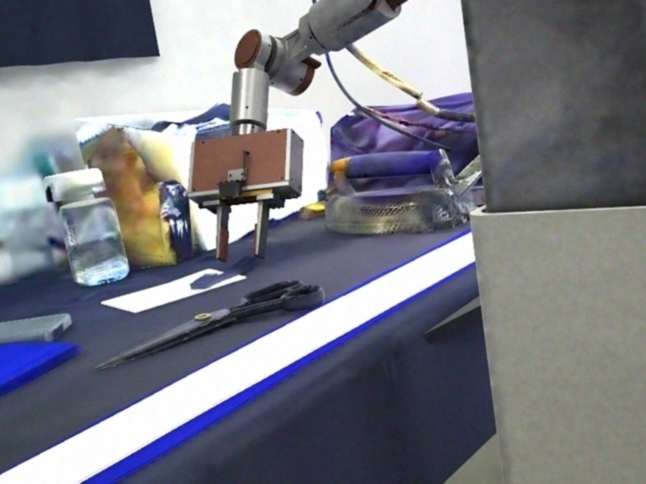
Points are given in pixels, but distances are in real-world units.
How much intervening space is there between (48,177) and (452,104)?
2.585 ft

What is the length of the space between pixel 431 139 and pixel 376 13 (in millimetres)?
388

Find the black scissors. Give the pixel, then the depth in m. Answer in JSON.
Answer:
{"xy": [276, 297], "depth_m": 0.891}

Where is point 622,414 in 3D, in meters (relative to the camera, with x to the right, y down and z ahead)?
(0.185, 0.107, 0.527)

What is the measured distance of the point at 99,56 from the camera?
4.715 feet

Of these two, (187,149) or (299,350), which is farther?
(187,149)

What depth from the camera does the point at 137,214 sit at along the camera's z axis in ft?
4.086

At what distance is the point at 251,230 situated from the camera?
1.402 metres

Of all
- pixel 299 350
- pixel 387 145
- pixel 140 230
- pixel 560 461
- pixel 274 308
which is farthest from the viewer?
pixel 387 145

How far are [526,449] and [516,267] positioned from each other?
0.126 metres

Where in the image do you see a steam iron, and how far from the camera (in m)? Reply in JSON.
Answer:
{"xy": [376, 206], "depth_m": 1.232}

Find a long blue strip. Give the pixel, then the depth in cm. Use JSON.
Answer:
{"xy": [129, 465], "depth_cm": 54.1}

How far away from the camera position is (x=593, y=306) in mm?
521

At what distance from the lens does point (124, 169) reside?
126.7 centimetres

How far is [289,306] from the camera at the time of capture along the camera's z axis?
33.89 inches

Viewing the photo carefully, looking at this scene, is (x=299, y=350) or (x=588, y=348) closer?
(x=588, y=348)

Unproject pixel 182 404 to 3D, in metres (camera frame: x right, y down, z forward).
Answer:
(-0.103, 0.119, 0.627)

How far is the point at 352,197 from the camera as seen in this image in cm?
127.0

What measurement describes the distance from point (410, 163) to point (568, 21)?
0.746 metres

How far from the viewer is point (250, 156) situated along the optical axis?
3.772 feet

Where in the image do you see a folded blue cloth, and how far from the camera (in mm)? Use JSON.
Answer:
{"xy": [17, 367], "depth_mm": 784}

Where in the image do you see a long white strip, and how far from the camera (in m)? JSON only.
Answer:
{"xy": [315, 324], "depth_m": 0.783}
